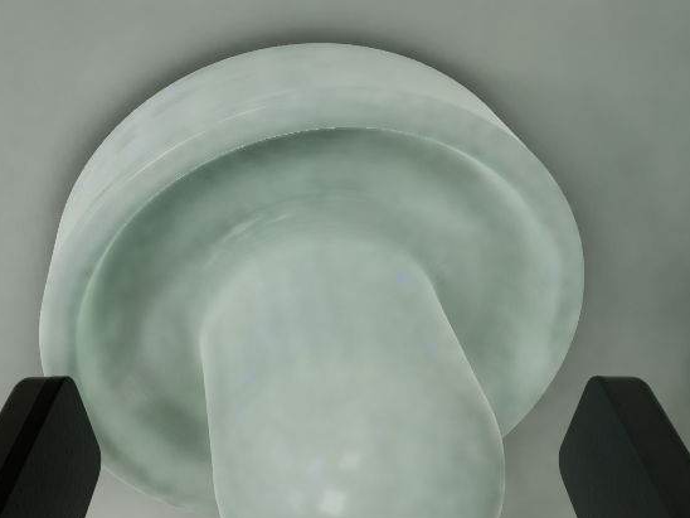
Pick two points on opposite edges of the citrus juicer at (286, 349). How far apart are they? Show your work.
Real size ≈ 7.2 cm
Opposite edges: (219, 517), (406, 56)
Apparent size = √((406 - 219)² + (517 - 56)²) = 497 px
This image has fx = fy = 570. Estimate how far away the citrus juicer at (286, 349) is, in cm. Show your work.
Depth = focal length × real size / apparent size = 570 × 7.2 / 497 = 8.3 cm
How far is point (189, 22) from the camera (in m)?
0.089
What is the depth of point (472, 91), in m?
0.104
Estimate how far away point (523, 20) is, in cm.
9.8
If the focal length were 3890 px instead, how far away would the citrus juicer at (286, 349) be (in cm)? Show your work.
Depth = focal length × real size / apparent size = 3890 × 7.2 / 497 = 56.4 cm
